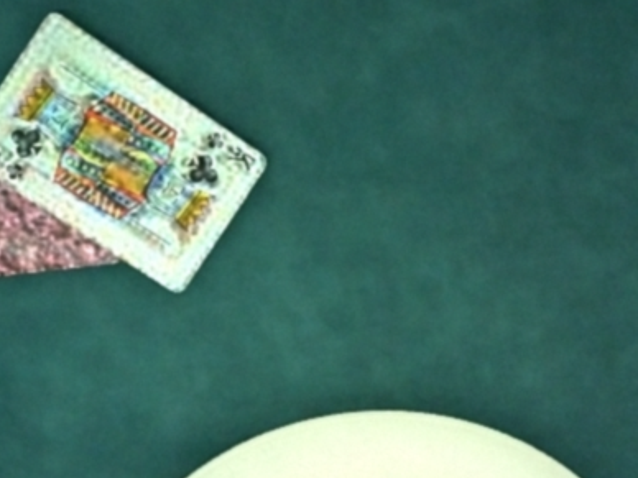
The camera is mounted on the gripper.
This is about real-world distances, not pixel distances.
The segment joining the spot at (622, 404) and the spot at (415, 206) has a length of 101 mm.
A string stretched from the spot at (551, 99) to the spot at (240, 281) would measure 120 mm.
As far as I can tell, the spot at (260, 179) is 391 mm from the camera.
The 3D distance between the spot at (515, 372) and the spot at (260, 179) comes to 110 mm.
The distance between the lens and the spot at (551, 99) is 384 mm.
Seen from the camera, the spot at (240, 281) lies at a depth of 400 mm.
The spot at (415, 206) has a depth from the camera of 393 mm.
